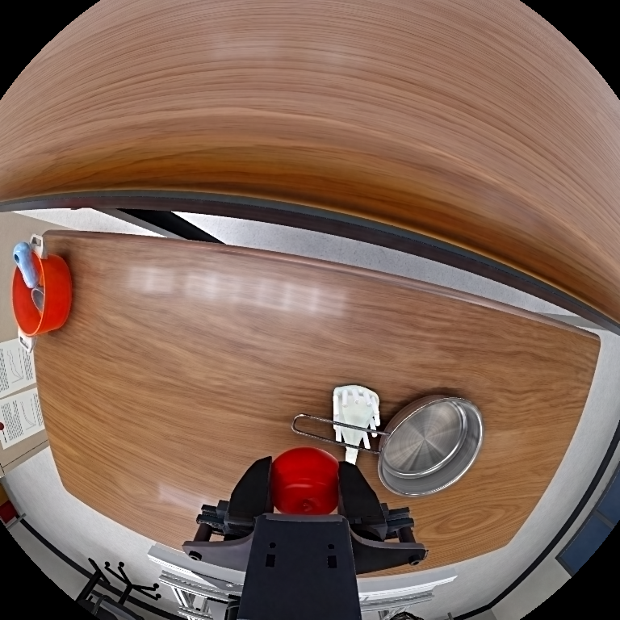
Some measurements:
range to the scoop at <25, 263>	13cm
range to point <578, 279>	9cm
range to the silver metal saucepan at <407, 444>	19cm
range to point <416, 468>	19cm
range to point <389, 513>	9cm
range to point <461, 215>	9cm
